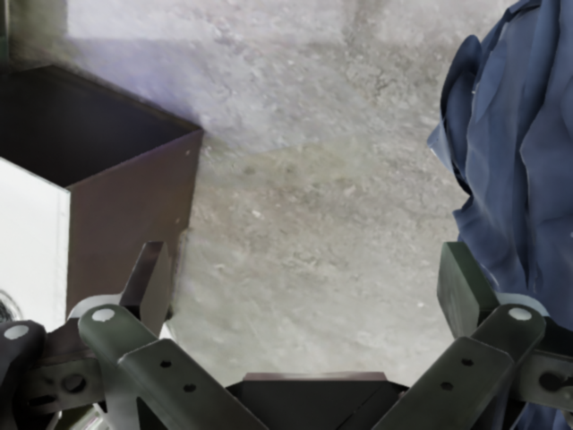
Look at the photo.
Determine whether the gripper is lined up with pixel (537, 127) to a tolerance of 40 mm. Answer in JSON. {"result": false}
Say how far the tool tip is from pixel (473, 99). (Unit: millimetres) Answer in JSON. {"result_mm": 142}
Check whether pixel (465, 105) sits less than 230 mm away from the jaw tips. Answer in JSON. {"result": true}
